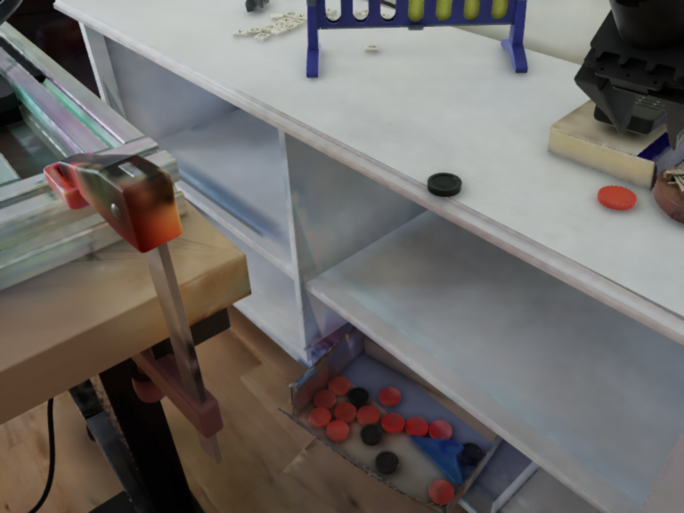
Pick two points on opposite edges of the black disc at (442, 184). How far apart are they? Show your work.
True size ≈ 3.2 cm
Edges: (427, 184), (462, 184)
Size in the image = 462 - 427 = 35 px
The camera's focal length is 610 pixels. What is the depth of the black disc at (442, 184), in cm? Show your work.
Depth = focal length × true size / size in the image = 610 × 3.2 / 35 = 55.8 cm
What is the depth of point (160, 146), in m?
1.28
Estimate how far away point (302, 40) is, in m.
0.89
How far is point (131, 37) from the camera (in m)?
0.93
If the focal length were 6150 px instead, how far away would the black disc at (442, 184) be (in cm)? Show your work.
Depth = focal length × true size / size in the image = 6150 × 3.2 / 35 = 562.3 cm
